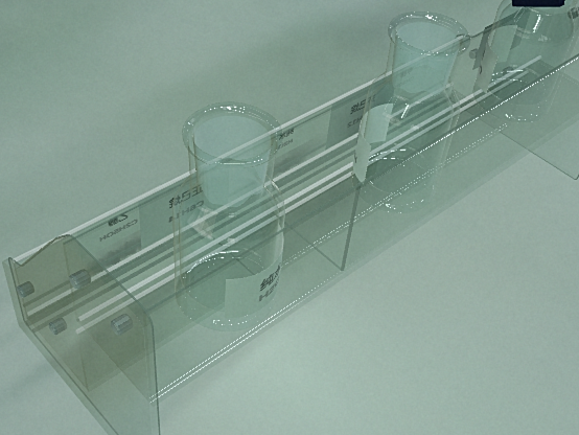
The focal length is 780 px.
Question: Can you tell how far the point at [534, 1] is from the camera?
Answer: 377 millimetres

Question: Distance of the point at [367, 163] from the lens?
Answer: 372 millimetres

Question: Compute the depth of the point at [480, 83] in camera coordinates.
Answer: 430 millimetres

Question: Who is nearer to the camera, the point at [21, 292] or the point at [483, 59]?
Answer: the point at [21, 292]

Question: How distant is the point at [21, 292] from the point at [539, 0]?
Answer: 278 millimetres

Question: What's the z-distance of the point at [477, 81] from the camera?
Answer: 435 millimetres

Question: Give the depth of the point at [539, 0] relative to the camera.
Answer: 375 millimetres

